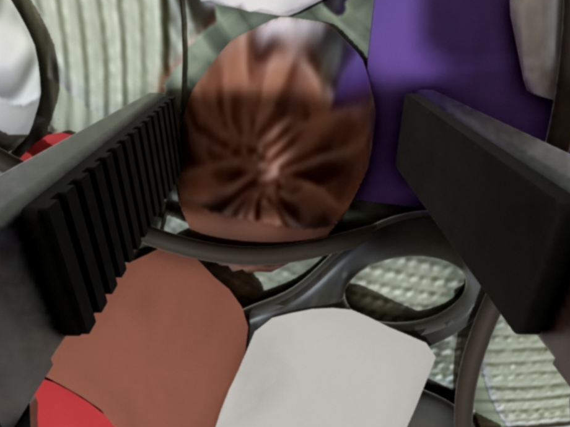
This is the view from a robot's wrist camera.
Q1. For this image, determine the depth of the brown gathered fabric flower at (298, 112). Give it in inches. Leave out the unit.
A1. 3.9

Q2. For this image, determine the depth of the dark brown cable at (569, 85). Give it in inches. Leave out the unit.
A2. 3.6

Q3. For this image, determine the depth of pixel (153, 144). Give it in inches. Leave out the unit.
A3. 3.2

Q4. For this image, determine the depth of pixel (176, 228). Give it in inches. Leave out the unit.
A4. 4.8

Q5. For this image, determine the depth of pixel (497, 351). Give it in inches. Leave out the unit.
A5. 5.4

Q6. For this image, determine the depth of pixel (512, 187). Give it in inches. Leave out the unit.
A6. 2.1

